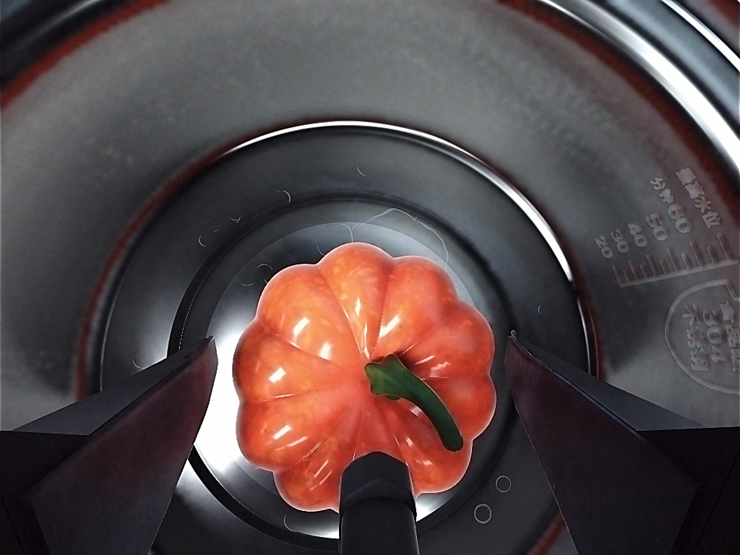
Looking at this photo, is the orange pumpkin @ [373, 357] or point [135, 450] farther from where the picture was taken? orange pumpkin @ [373, 357]
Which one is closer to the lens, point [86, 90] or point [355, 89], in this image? point [86, 90]
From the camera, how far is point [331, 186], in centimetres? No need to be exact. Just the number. 17
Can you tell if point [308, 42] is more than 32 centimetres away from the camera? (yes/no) No.
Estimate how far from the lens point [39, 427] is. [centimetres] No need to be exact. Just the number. 8
